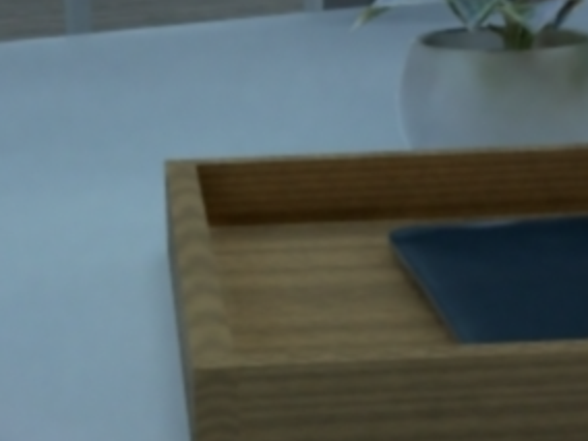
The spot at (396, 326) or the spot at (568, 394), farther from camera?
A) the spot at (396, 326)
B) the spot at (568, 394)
A) the spot at (396, 326)
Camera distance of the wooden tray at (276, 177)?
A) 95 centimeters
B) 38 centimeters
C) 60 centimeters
C) 60 centimeters
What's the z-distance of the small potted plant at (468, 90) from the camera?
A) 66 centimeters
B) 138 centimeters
A) 66 centimeters
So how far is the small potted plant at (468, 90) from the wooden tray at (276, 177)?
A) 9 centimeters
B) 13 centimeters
A) 9 centimeters
